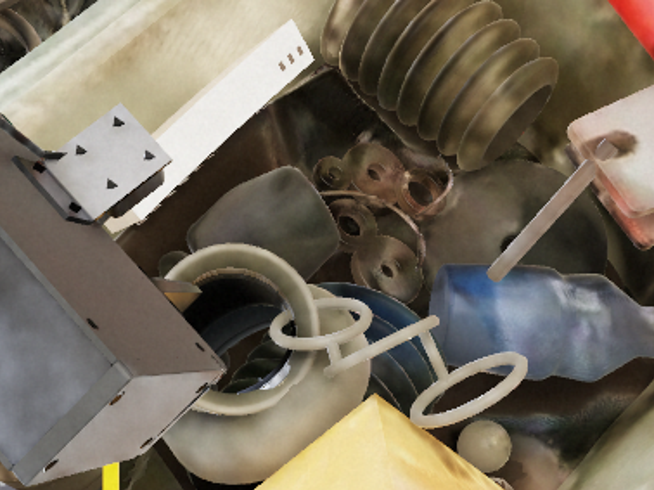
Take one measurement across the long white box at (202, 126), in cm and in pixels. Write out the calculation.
Actual size ~ 2.8 cm
Endpoints: (183, 106), (219, 144)
Apparent size = sqrt((219 - 183)**2 + (144 - 106)**2) = 52 px
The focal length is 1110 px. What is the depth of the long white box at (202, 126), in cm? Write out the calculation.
Distance from the camera = focal length * actual size / apparent size = 1110 * 2.8 / 52 = 59.8 cm
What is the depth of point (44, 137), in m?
0.577
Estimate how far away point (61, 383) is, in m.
0.294
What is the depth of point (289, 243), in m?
0.626
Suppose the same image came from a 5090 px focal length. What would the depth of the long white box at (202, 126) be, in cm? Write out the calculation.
Distance from the camera = focal length * actual size / apparent size = 5090 * 2.8 / 52 = 274.1 cm
